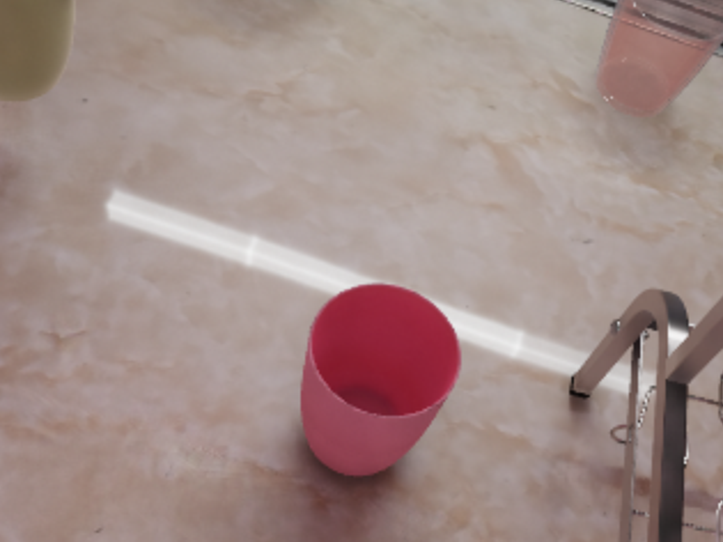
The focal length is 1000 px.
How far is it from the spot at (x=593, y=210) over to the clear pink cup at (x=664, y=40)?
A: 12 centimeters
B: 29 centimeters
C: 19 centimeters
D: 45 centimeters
A: 12 centimeters
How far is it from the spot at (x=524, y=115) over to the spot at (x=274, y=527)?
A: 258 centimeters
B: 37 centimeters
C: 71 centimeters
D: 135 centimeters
B: 37 centimeters
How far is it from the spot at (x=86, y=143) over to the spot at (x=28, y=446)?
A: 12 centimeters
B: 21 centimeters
B: 21 centimeters
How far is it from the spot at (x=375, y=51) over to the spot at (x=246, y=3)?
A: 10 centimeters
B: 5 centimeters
A: 10 centimeters
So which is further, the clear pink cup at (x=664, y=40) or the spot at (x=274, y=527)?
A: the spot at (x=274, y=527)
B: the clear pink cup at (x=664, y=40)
B: the clear pink cup at (x=664, y=40)
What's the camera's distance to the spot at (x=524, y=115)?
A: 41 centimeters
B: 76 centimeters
B: 76 centimeters
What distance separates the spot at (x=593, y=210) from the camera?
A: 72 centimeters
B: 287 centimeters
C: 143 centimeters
A: 72 centimeters
